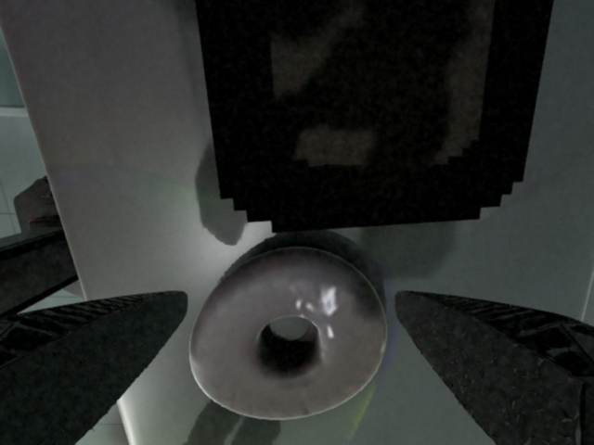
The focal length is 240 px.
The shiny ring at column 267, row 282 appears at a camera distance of 5 inches.
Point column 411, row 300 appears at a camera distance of 4 inches.
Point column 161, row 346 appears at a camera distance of 4 inches.
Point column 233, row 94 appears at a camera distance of 9 inches.
